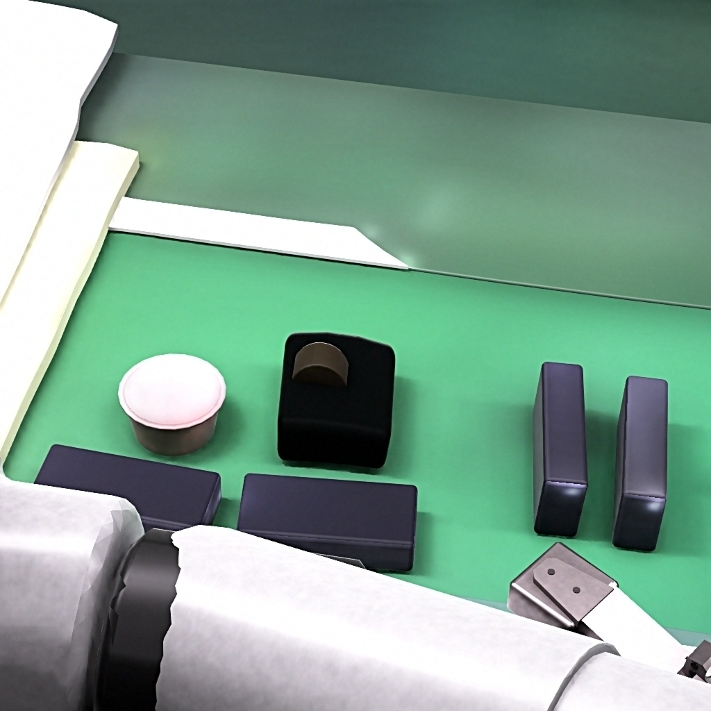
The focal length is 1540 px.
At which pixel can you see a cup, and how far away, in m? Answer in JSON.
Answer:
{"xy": [157, 391], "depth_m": 1.252}

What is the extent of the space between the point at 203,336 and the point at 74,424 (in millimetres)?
149

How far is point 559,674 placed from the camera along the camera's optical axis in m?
0.48

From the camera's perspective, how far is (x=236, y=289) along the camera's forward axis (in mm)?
1410

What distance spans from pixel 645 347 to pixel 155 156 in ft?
1.73

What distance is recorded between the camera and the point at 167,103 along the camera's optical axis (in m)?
1.62

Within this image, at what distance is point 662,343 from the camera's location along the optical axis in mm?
1378

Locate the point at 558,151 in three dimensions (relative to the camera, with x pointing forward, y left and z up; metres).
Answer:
(1.581, -0.208, 0.210)

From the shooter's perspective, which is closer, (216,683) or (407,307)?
(216,683)

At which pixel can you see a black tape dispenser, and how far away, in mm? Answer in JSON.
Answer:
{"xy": [342, 383], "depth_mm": 1247}

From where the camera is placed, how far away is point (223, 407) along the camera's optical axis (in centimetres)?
129.8

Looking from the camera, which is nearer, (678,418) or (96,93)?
(678,418)

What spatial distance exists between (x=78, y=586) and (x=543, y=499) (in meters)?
0.69

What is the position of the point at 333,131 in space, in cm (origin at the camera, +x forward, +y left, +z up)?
(159.1, 2.3, 23.1)

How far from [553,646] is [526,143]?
45.11 inches

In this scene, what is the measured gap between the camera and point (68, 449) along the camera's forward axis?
1.21 meters

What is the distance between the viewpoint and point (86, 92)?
1.56 metres

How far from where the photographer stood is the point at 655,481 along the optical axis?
1170 millimetres

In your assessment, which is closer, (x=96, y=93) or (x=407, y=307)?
(x=407, y=307)
